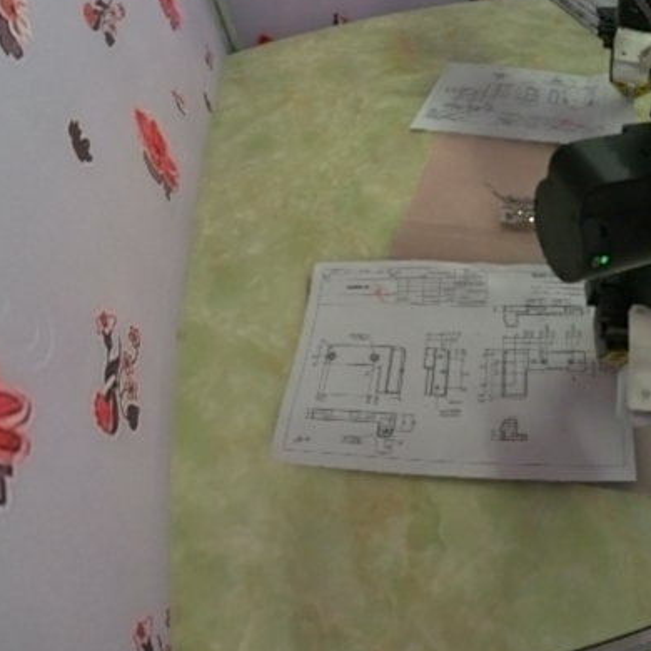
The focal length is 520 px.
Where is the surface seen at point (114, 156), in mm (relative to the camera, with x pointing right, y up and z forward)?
(-210, 168, 464)

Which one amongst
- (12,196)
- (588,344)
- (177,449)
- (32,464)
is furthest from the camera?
(177,449)

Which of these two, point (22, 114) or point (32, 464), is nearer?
point (32, 464)

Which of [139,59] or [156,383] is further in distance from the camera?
[139,59]

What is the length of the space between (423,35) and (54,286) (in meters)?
0.802

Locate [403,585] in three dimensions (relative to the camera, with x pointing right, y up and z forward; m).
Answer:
(0.054, -0.187, 0.337)

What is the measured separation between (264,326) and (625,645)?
0.438m

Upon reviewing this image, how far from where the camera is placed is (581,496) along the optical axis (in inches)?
13.32

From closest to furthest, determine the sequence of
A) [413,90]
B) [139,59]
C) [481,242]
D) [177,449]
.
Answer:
1. [177,449]
2. [481,242]
3. [139,59]
4. [413,90]

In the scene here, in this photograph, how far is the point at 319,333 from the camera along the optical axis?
0.487m

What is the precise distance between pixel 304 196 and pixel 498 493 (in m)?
0.416

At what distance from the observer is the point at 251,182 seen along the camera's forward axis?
2.182ft

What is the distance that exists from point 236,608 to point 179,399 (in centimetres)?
20.9

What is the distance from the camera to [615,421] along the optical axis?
357 mm

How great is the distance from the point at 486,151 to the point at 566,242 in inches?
15.94

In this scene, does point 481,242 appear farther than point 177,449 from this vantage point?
Yes

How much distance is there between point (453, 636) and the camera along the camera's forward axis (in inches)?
12.02

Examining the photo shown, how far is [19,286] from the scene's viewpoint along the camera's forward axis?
0.981 feet

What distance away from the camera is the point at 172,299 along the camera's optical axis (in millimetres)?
539

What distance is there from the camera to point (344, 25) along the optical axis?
3.097ft

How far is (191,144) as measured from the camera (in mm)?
696

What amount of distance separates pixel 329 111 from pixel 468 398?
1.686ft

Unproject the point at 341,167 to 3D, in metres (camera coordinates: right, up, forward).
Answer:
(0.019, 0.201, 0.637)
